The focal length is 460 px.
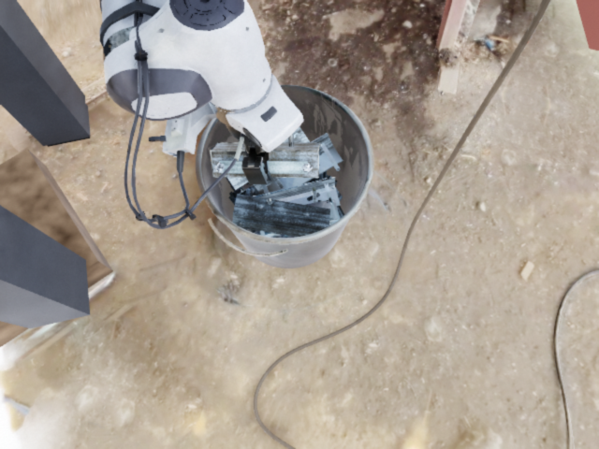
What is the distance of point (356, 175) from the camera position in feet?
2.982

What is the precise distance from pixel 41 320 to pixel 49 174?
1.269ft

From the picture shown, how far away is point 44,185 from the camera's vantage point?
100.7cm

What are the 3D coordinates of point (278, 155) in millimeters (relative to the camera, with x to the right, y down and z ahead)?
(-34, -111, 747)

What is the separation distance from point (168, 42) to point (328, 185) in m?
0.498

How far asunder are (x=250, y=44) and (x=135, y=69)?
0.120 m

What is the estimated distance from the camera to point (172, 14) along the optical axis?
44.1 centimetres

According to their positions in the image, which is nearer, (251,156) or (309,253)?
(251,156)

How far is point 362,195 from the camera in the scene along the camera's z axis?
78.3 cm

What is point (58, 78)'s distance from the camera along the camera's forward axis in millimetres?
1006

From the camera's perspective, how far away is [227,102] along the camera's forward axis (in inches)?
21.42

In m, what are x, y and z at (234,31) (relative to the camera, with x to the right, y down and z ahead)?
(-0.063, -0.187, 0.449)

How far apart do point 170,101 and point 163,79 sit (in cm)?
2.8

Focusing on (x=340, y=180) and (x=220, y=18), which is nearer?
(x=220, y=18)

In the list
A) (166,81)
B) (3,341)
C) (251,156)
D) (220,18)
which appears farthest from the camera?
(3,341)

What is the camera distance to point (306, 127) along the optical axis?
0.956m

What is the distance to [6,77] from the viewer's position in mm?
900

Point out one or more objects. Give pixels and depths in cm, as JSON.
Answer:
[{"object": "metal bracket", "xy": [293, 194], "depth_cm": 90.1}, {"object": "grinder cord", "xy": [468, 131], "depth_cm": 63.0}]
